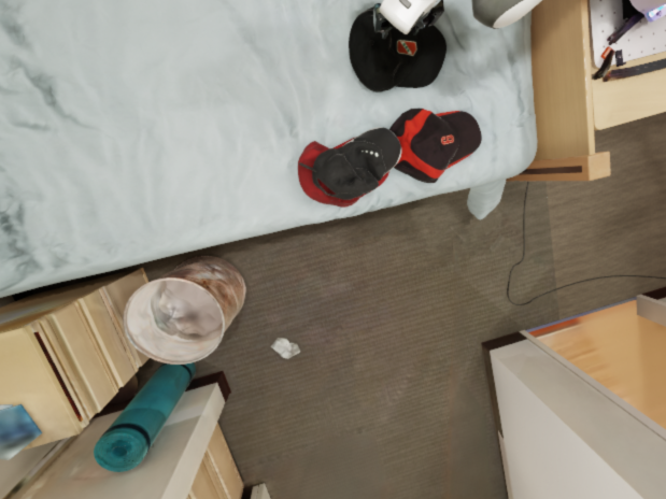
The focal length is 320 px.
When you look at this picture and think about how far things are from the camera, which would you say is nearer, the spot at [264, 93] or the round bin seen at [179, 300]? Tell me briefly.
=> The spot at [264, 93] is closer.
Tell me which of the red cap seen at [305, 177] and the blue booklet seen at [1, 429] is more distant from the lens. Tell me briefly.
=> the blue booklet
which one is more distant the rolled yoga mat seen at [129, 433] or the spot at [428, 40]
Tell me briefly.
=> It's the rolled yoga mat seen at [129, 433].
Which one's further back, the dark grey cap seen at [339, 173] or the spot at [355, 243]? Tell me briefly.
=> That would be the spot at [355, 243].
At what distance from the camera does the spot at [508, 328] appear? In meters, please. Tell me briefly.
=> Estimated at 1.95 metres.
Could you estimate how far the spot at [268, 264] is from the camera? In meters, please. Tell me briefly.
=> 1.79 metres, roughly.
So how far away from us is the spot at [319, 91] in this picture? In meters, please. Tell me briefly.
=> Depth: 0.89 metres.
